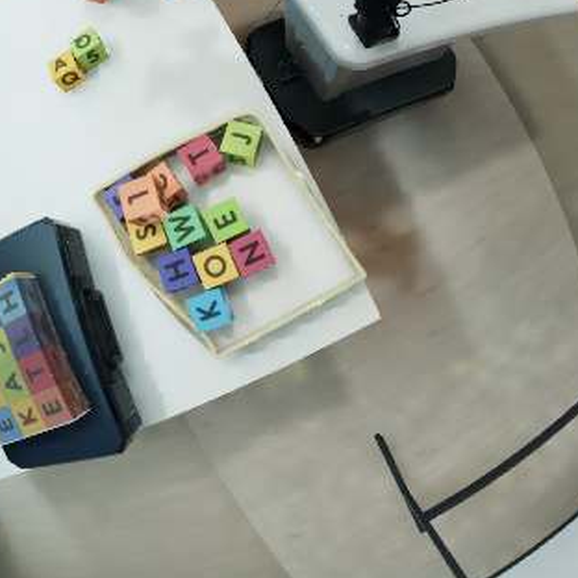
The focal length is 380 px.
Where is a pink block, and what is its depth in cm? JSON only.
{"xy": [245, 251], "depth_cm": 49.8}
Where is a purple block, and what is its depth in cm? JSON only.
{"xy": [173, 278], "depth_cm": 49.5}
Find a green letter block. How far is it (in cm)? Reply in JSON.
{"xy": [91, 58], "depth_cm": 52.4}
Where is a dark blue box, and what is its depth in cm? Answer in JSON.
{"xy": [63, 293], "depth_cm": 45.3}
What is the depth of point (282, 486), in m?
1.275
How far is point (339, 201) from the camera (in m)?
1.304
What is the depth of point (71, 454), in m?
0.448
